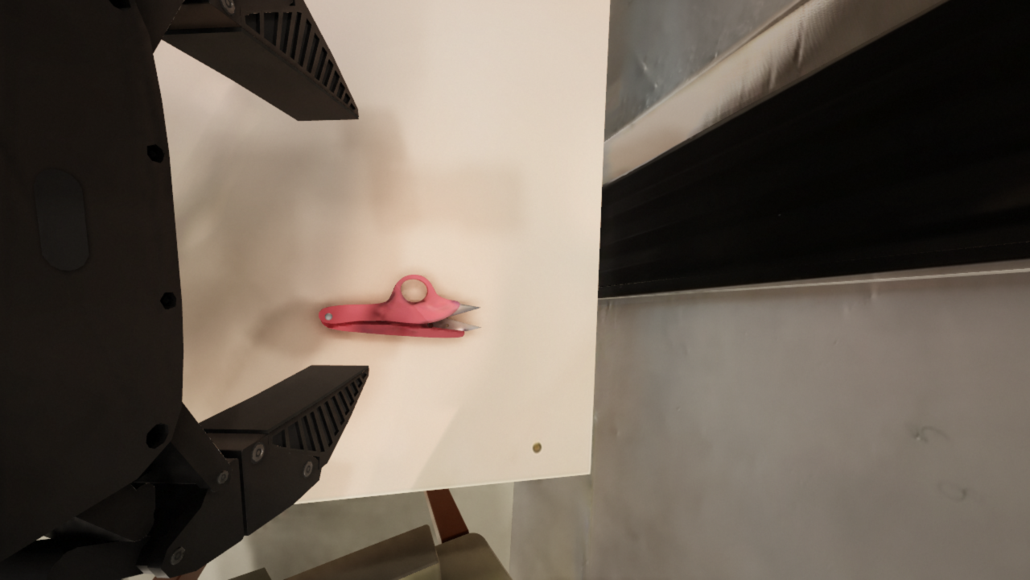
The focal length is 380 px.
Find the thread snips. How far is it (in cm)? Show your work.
Location: (430, 308)
Opposite edges: (399, 335), (402, 278)
Size in pixels = √((402 - 399)² + (335 - 278)²) = 57 px
Real size ≈ 4.2 cm
Distance from the camera = focal length · real size / size in pixels = 380 · 4.2 / 57 = 28.0 cm
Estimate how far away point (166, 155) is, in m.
0.065
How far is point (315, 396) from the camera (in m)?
0.137
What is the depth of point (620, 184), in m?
0.702
